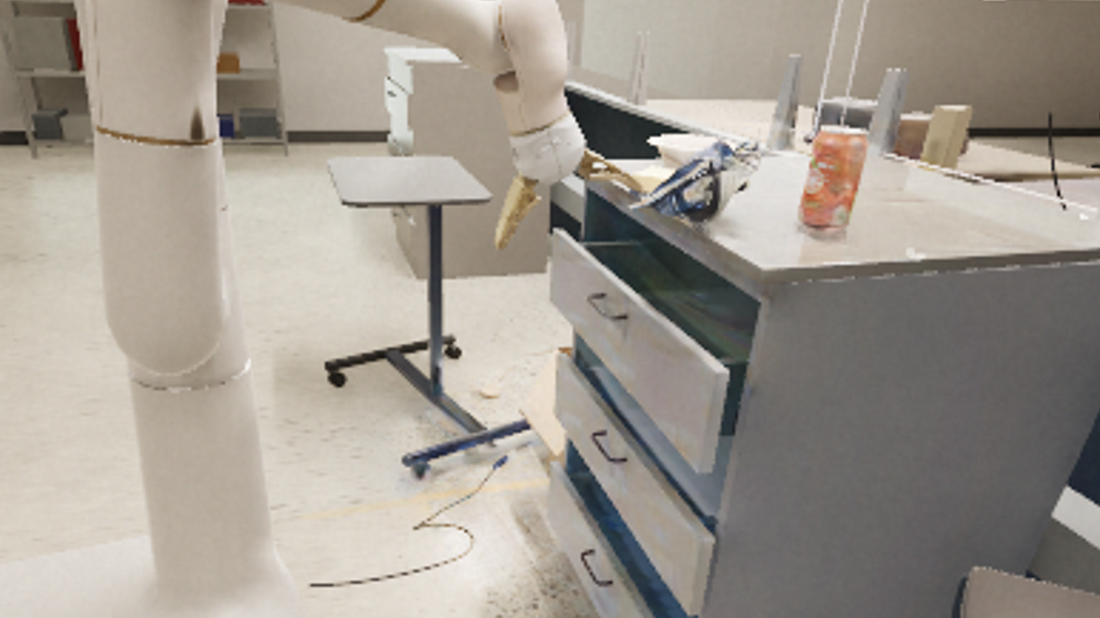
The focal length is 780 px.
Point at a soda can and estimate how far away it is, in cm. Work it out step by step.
Location: (822, 209)
Opposite edges: (821, 230), (844, 128)
Apparent span = sqrt((844 - 821)^2 + (230 - 128)^2) = 105 px
Physical span ≈ 12.2 cm
Distance = focal length * physical span / apparent span = 780 * 12.2 / 105 = 90.6 cm
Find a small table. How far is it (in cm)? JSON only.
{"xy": [411, 180], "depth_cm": 210.3}
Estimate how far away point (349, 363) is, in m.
2.457
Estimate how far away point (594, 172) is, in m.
1.039
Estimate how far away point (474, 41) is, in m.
0.888
